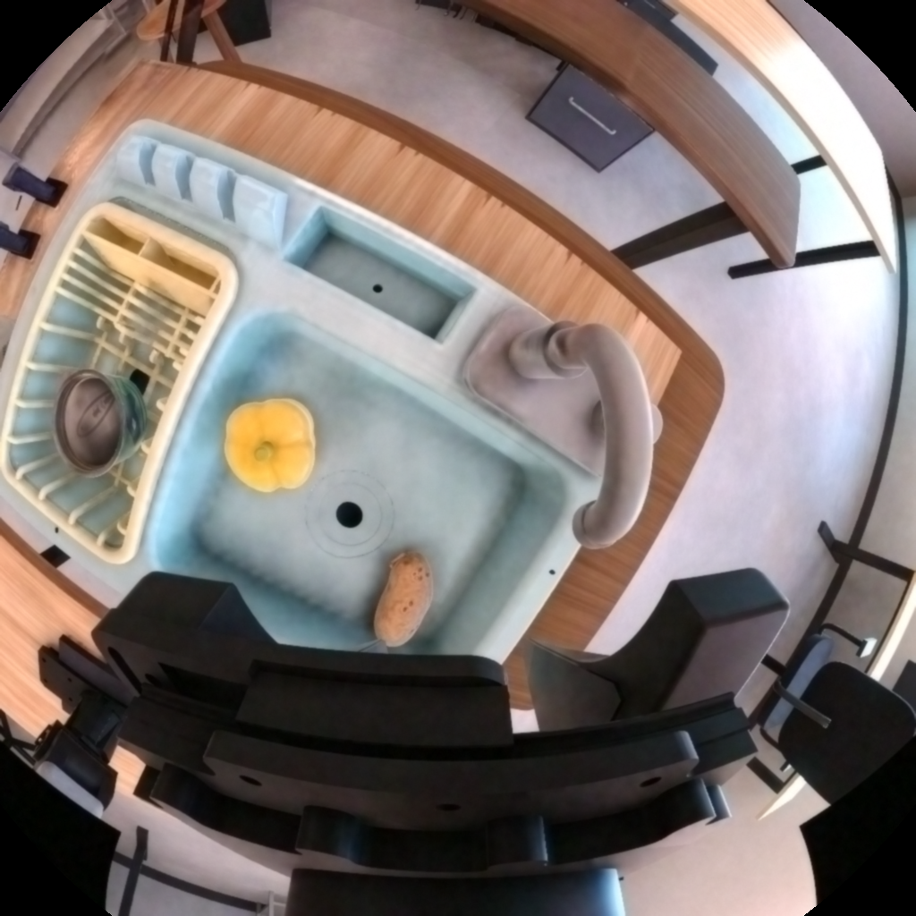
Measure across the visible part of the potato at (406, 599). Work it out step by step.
Actual span ≈ 3.2 cm
Opposite edges: (382, 593), (429, 606)
Span in the image = √((429 − 382)² + (606 − 593)²) = 49 px
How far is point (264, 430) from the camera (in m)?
0.178
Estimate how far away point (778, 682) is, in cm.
104.9
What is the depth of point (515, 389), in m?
0.193
